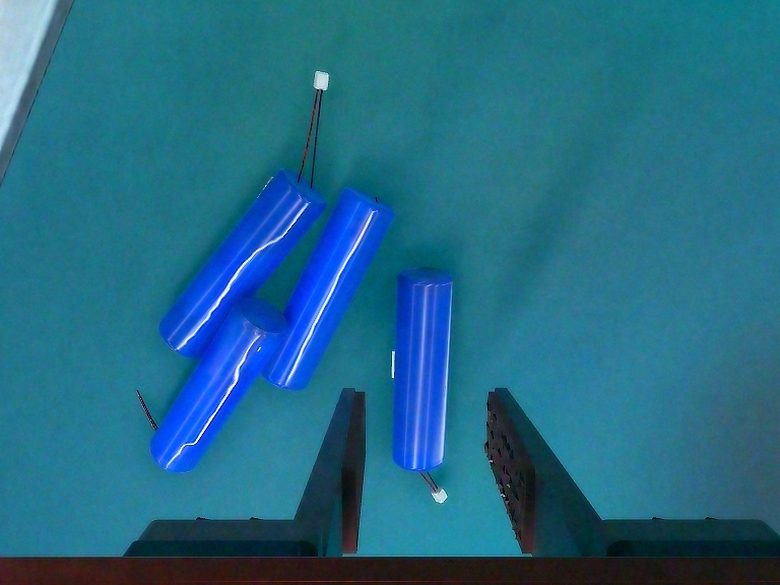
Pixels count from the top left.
Tell me the actual length of the blue cylinder at (x=411, y=423). Give it in inches. Roughly is fine.
About 3 inches
Give me the depth of the blue cylinder at (x=411, y=423). Give it in inches. Roughly is fine.
About 9 inches
How far does the cylinder at (x=251, y=244) lie from the point of view of this shot? Give it in inches. Roughly is fine.
About 8 inches
I'm wondering how far the cylinder at (x=251, y=244) is from the blue cylinder at (x=411, y=423). Give it in inches. Roughly is fine.
About 3 inches
